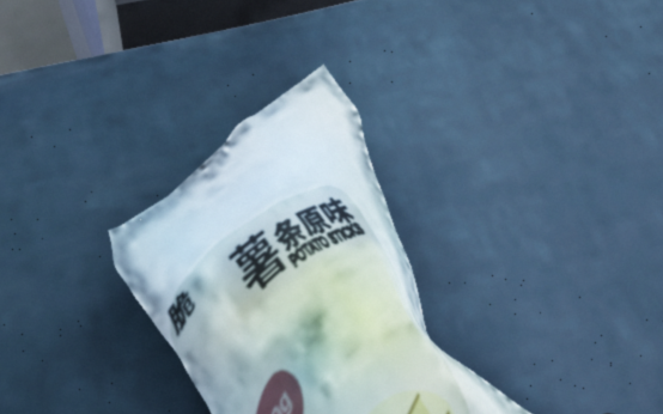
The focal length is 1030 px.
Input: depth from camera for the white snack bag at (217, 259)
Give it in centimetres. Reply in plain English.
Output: Seen from the camera, the white snack bag at (217, 259) lies at a depth of 36.1 centimetres.
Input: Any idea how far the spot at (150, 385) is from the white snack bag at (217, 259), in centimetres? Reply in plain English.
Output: The spot at (150, 385) and the white snack bag at (217, 259) sit about 6.4 centimetres from each other.
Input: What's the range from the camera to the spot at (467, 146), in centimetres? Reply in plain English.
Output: The distance between the lens and the spot at (467, 146) is 45.5 centimetres.
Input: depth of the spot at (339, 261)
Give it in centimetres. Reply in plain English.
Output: Relative to the camera, the spot at (339, 261) sits at a depth of 36.2 centimetres.
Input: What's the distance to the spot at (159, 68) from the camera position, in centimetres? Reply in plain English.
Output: Looking through the camera, the spot at (159, 68) is about 46.2 centimetres away.
